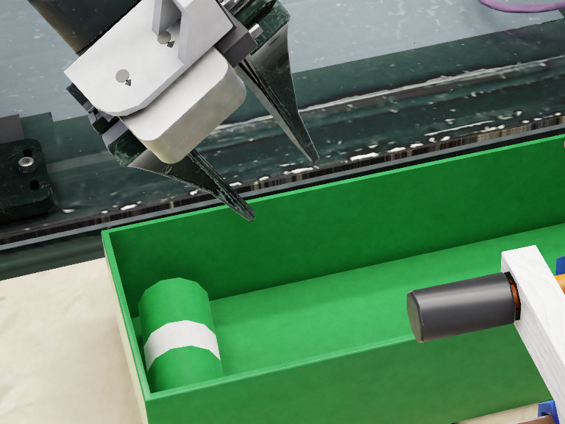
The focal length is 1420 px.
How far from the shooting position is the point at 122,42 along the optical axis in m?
0.509

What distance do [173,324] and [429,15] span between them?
0.402m

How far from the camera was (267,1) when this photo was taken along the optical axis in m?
0.555

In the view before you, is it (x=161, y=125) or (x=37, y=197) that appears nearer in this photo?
(x=161, y=125)

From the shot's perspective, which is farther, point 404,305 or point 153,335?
point 404,305

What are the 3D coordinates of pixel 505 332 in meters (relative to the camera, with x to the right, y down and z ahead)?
(0.114, 0.062, 0.729)

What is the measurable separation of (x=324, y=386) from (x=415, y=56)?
14.84 inches

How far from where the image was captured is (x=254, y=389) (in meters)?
0.707

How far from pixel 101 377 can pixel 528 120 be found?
1.149 ft

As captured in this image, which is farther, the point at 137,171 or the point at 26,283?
the point at 137,171

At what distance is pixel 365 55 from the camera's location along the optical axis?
103.5 centimetres

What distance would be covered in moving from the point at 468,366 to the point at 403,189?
0.134 meters

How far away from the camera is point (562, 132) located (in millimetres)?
980

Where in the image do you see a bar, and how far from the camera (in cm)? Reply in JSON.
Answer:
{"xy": [477, 295], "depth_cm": 53.8}

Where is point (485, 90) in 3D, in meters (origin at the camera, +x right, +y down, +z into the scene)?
(0.142, -0.085, 0.997)

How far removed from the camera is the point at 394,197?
32.79 inches

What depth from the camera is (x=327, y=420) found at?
0.735 m

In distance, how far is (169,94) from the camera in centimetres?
50.3
